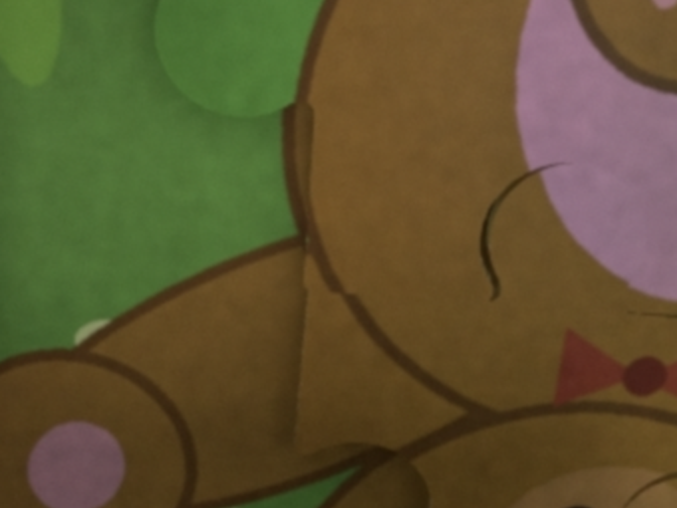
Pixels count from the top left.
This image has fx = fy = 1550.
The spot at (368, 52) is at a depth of 0.118 m.
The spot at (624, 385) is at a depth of 0.129 m.
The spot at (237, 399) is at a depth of 0.132 m.
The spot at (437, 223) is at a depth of 0.123 m.
